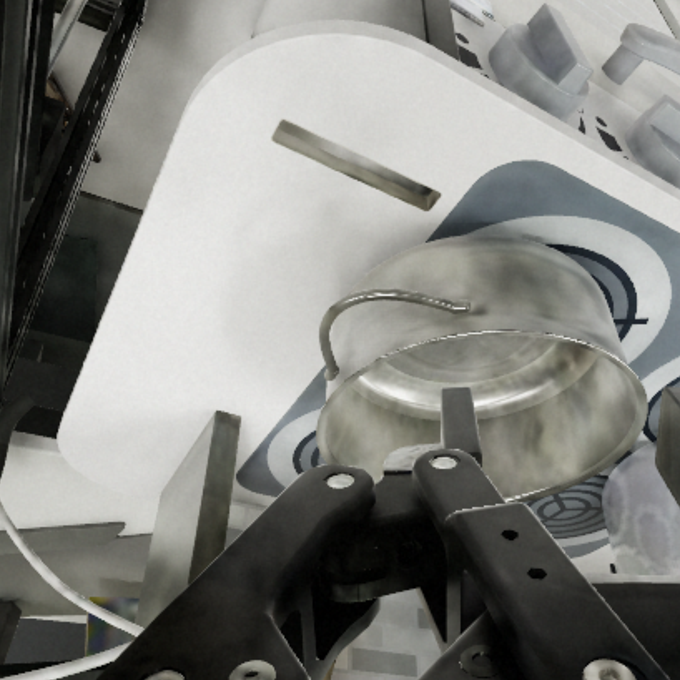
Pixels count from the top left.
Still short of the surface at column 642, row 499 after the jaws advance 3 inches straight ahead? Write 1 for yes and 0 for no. 1
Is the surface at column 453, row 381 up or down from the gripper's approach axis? down
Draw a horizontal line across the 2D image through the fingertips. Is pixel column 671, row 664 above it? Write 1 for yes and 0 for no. 0
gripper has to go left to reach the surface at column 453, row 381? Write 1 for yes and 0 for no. 1
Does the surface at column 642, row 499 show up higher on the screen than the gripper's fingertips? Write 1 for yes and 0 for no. 0
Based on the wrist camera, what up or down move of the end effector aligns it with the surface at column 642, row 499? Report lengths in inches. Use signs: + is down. 4.5
